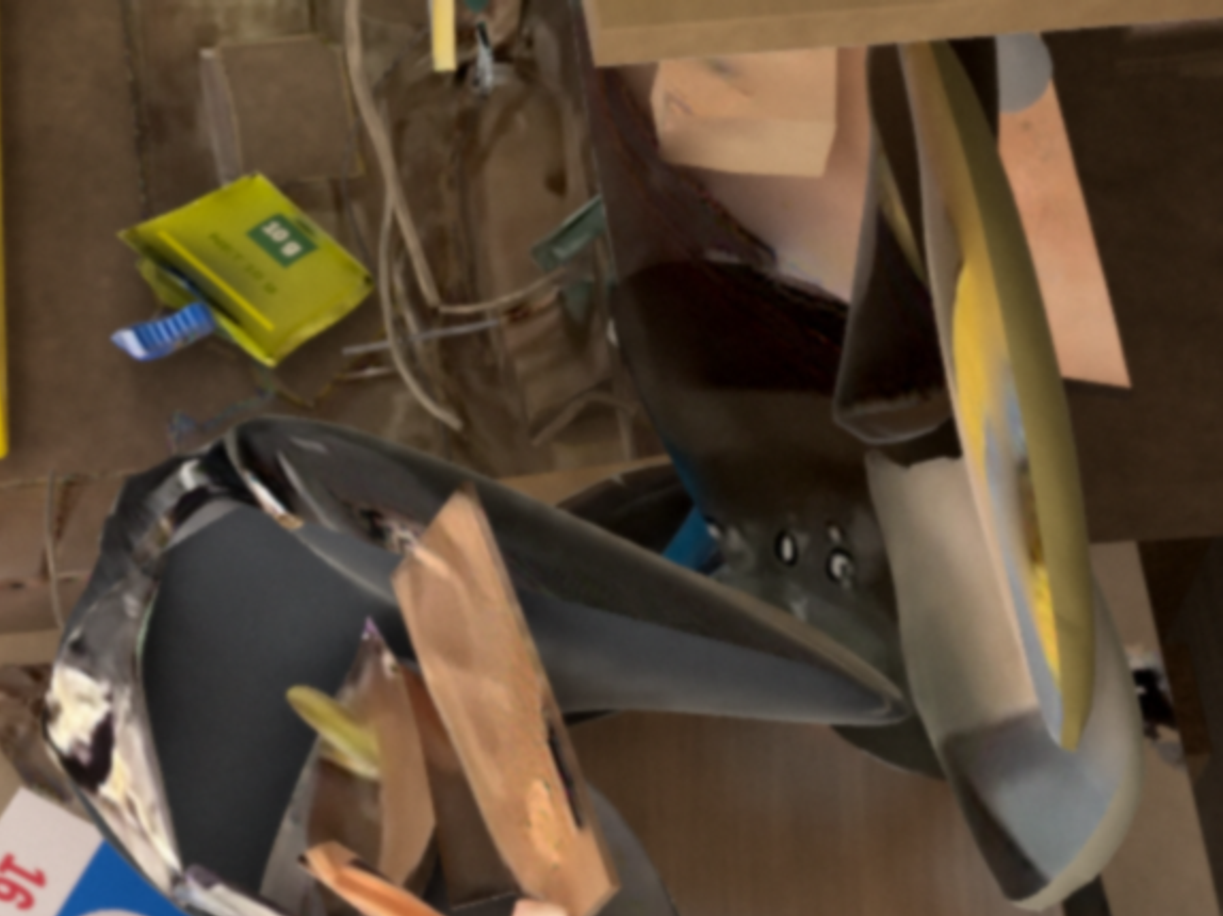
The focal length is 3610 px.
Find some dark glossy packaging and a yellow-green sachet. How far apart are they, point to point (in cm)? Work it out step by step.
Dark glossy packaging: pixel (378, 704), depth ≈ 85.5 cm
Yellow-green sachet: pixel (216, 258), depth ≈ 109.7 cm
Gap across the image ≈ 15.2 cm
Depth gap = 109.7 - 85.5 = 24.2 cm
Distance = √(gap across the image² + depth gap²) = √(15.2² + 24.2²) = 28.6 cm
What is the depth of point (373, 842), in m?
0.848
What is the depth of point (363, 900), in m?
0.819
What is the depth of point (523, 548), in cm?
82.0
